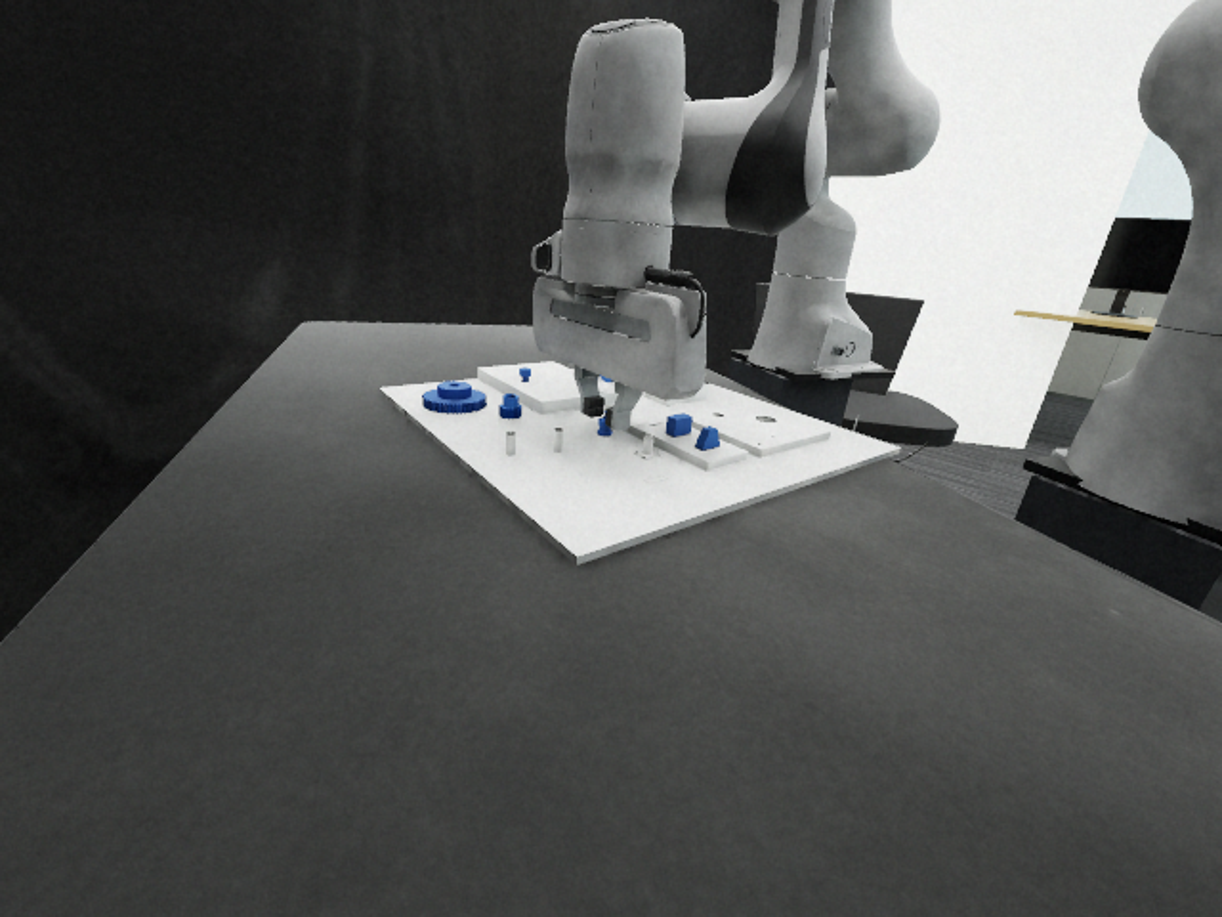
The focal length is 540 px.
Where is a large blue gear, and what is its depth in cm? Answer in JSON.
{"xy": [461, 396], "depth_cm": 53.4}
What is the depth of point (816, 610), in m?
0.291
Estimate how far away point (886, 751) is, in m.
0.211
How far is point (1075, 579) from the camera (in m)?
0.340
